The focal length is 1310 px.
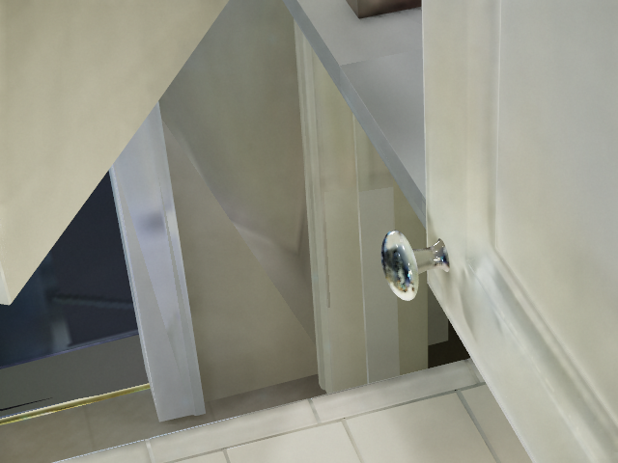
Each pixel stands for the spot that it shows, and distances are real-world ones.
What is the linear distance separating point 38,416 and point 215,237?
54.1cm

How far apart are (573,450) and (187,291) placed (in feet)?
6.28

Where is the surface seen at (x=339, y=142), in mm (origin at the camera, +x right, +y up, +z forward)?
(50, 146, 2141)

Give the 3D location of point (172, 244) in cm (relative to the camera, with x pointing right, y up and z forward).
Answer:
(-23.2, -2.2, 223.1)

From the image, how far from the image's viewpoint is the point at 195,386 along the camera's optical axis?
243.3 centimetres

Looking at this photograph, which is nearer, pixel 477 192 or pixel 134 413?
pixel 477 192

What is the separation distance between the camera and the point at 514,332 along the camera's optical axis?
503 mm

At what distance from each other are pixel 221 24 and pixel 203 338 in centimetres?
63.8

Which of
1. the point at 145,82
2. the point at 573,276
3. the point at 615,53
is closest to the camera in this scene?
the point at 615,53

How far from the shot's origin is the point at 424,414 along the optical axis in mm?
1189

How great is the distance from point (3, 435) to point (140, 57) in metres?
1.88

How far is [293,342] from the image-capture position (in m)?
2.50

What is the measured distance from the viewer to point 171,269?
226.4 cm

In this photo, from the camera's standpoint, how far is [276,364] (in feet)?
8.27

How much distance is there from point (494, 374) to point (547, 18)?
183mm

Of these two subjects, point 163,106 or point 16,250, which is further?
point 163,106

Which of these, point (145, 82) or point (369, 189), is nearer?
point (145, 82)

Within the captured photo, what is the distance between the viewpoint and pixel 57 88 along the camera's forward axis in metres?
0.65

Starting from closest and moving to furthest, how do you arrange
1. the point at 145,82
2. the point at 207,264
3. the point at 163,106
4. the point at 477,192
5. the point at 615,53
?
the point at 615,53
the point at 477,192
the point at 145,82
the point at 163,106
the point at 207,264

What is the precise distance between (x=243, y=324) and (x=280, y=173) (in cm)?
33.2

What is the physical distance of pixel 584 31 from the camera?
0.38 meters

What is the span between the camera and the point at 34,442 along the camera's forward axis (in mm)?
2467

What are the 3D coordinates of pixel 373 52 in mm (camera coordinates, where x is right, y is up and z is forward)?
(37, 105, 767)
